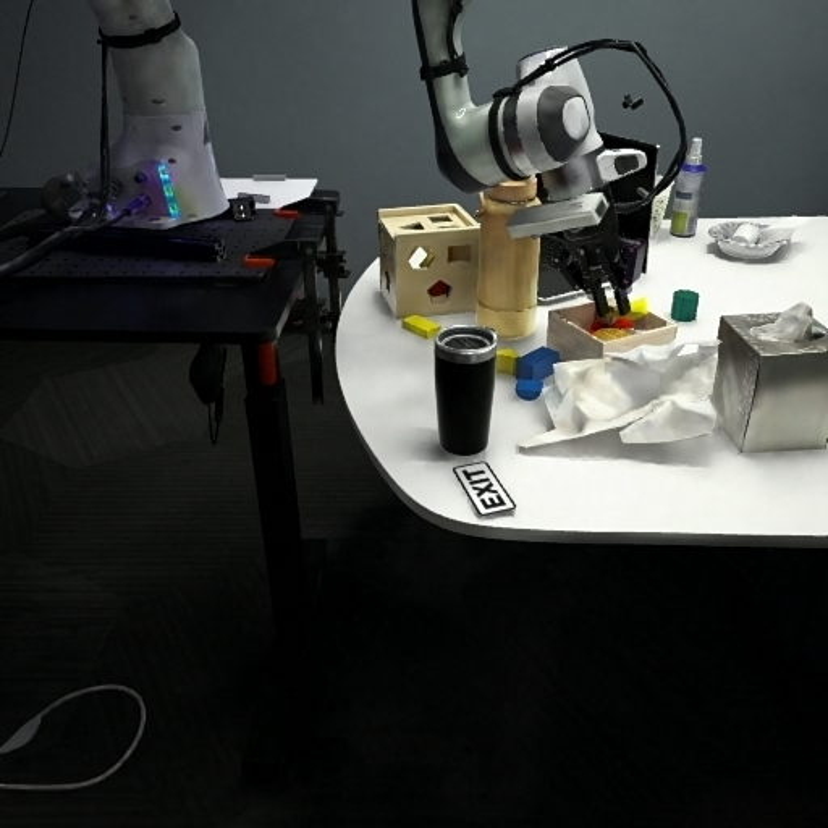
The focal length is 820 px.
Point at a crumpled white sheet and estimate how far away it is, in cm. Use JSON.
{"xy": [646, 384], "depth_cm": 101.1}
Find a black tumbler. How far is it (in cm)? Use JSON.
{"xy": [469, 432], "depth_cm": 95.4}
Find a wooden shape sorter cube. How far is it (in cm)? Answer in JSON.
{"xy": [453, 269], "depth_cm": 131.1}
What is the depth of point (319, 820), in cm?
136.8
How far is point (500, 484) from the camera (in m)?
0.918
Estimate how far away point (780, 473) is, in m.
0.940
